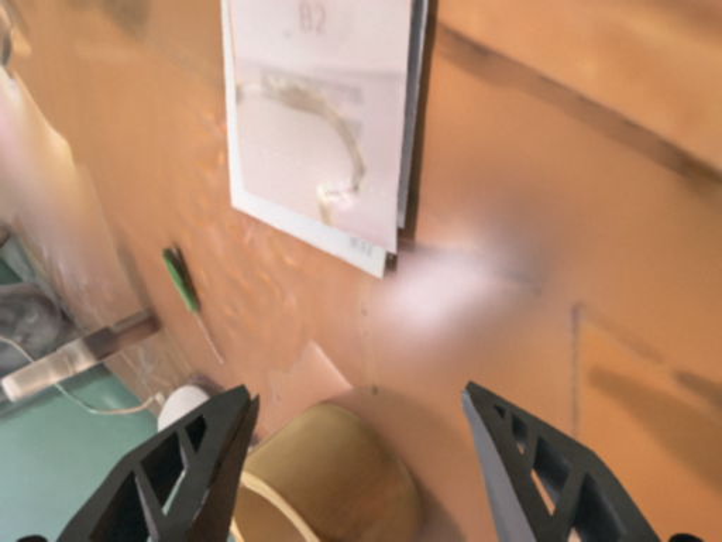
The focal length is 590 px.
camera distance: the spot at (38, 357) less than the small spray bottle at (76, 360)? no
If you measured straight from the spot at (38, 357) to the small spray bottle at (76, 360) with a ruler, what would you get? My estimate is 18.1 cm.
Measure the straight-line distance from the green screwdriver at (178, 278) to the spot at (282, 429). Straight line: 12.8 cm.
